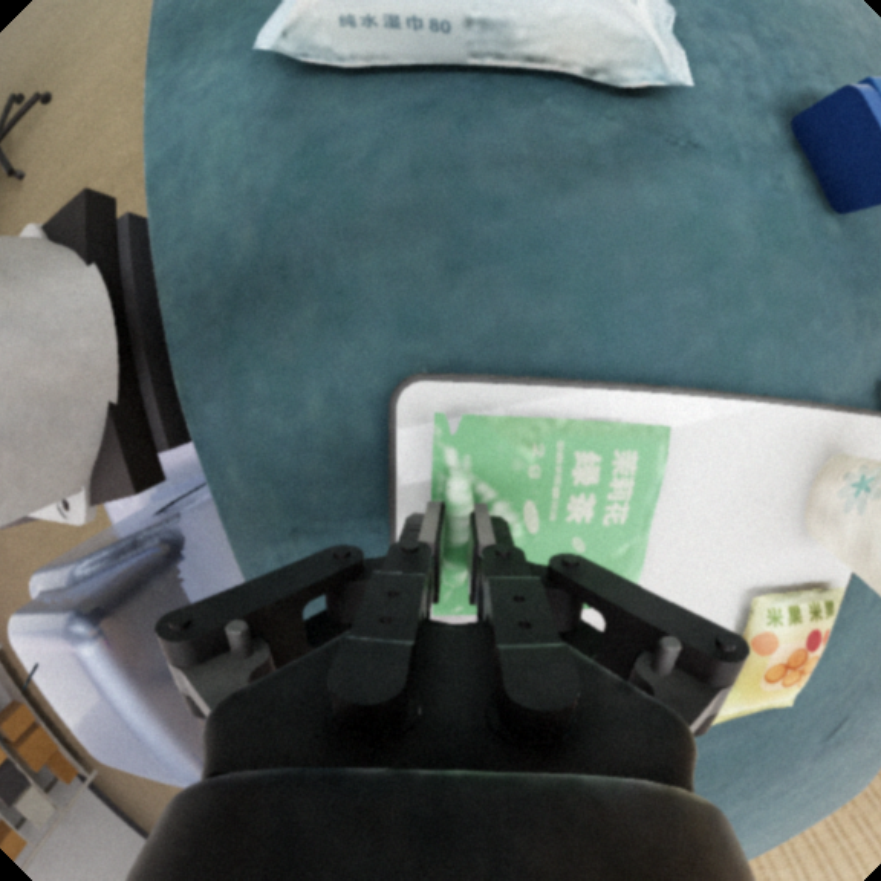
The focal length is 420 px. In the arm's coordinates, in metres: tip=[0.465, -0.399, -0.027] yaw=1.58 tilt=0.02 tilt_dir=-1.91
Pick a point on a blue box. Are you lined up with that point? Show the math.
Blue box: at (826, 164)
Going straight down, the gripper lands at: (458, 506)
Error right in the image ~ 0.191 m
Error up in the image ~ 0.191 m
Image right, in the arm's axes = (cos(yaw), sin(yaw)) = (cos(1.58), sin(1.58)) = (-0.009, 1.000)
Image up, in the arm's axes = (-sin(yaw), cos(yaw)) = (-1.000, -0.009)
Move = error right * image right + error up * image up = 0.191 * (-0.009, 1.000) + 0.191 * (-1.000, -0.009) = (-0.193, 0.189) m
Goal = tip + move = (0.465, -0.399) + (-0.193, 0.189) = (0.272, -0.210) m
Length of the move = sqrt((-0.193)**2 + 0.189**2) = 0.270 m
Lined up (within 0.02 m)? 0.270 >= 0.02, so no
